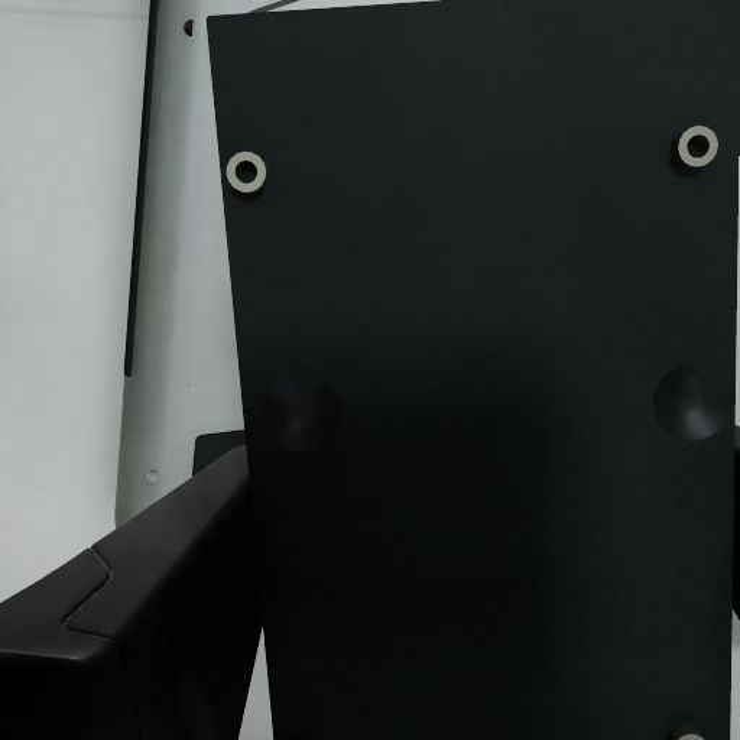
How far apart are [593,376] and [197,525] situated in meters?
0.046

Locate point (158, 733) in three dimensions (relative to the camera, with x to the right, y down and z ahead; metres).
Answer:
(-0.018, 0.030, 0.067)

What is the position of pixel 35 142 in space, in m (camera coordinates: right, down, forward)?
(-0.076, -0.051, 0.181)

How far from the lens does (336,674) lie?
0.098 metres

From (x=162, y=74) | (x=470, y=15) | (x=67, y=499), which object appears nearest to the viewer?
(x=470, y=15)

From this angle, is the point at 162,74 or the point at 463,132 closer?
the point at 463,132

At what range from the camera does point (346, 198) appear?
0.288 feet

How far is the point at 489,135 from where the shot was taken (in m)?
0.087

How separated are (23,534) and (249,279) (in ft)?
0.459

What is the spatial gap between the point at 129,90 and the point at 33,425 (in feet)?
0.268

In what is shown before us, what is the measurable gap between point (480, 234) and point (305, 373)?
2.5cm

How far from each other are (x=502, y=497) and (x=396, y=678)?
0.026 meters

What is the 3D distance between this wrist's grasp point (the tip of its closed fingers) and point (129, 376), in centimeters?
9.3

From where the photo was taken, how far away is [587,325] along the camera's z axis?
9.0 cm

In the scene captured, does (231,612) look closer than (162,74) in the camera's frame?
Yes

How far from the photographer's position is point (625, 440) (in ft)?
0.304

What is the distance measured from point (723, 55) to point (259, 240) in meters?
0.053

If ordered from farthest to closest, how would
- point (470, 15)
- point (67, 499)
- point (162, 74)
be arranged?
point (67, 499) → point (162, 74) → point (470, 15)

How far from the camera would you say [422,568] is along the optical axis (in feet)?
0.313

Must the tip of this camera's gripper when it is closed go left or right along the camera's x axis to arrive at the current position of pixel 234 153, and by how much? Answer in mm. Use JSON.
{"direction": "left", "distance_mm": 27}

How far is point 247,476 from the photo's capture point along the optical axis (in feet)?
0.312

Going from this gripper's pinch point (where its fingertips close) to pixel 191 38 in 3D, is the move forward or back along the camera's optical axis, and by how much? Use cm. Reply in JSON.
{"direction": "forward", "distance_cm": 4.8}

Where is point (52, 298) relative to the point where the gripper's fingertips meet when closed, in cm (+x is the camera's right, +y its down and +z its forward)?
(-8.6, -3.1, 7.6)

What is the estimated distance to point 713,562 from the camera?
9.5cm

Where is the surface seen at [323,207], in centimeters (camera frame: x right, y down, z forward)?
(-0.5, -1.8, 8.8)

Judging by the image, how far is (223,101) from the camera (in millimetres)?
86

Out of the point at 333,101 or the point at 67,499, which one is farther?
the point at 67,499
